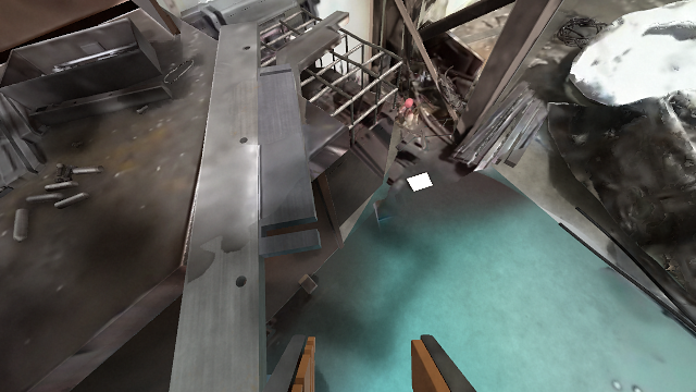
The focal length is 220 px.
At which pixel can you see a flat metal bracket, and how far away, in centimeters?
(327,35), 57.7 centimeters

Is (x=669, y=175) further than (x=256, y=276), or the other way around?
(x=669, y=175)

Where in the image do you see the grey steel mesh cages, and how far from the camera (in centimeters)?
(352, 124), 56.4 centimeters

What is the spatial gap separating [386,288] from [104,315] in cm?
82.7

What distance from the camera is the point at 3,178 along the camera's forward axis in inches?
10.44

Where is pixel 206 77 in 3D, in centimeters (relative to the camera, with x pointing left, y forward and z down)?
(23.2, 35.3, -19.3)

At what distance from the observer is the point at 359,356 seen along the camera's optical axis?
78.2 centimetres

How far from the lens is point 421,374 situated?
57mm

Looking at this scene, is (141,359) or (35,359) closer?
(35,359)

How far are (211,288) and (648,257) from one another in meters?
1.53

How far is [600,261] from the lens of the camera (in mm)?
886

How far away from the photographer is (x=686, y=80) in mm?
958

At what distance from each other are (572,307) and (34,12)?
1.66 metres

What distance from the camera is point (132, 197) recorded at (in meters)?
0.25

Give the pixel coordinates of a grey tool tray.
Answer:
(77, 82)

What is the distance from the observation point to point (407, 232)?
98.3 centimetres

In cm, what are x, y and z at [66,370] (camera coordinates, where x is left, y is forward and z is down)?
(24.7, 18.9, 15.3)

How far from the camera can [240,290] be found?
0.19m

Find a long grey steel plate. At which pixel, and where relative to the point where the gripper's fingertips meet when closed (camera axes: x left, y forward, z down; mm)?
(222, 219), offset (132, 152, -27)

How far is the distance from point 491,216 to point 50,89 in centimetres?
131.3

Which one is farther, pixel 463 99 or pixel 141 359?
pixel 463 99
